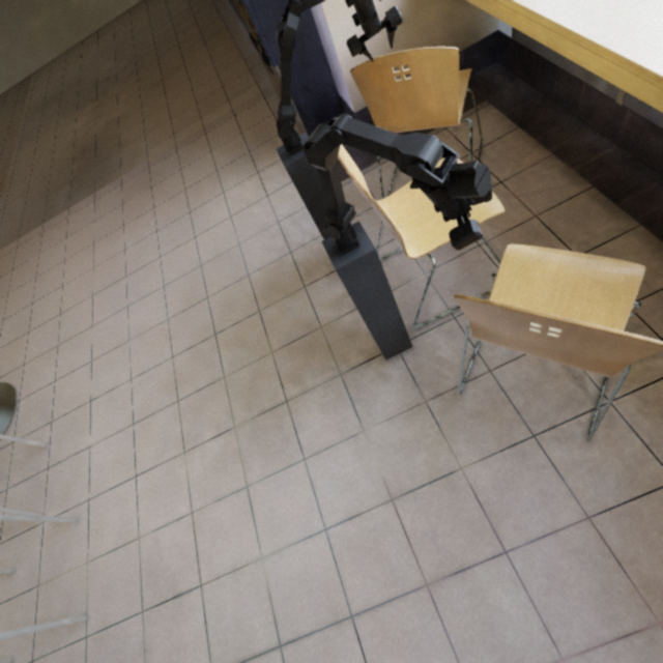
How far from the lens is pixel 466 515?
1.405m

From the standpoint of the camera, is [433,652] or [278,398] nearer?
[433,652]

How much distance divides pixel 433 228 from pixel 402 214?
0.163m

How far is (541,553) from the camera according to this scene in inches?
50.55

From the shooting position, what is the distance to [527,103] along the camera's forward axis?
2.224 m

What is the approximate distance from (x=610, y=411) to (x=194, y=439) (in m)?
1.838

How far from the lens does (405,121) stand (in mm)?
1734

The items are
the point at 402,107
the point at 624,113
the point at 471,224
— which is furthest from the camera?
the point at 624,113

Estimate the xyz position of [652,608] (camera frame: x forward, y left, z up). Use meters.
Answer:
(1.140, -0.961, -0.831)

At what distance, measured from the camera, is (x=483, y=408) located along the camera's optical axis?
1553mm

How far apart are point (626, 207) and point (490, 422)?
1184 millimetres

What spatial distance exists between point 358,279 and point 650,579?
4.242 ft

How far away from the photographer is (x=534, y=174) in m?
1.985

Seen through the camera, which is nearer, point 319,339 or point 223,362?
point 319,339

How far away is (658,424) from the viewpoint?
4.381 feet

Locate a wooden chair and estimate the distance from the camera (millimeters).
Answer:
(534, 299), 1228 millimeters

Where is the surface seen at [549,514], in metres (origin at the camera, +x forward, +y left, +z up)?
(1.324, -0.759, -0.637)

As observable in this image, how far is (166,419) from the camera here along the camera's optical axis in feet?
6.809
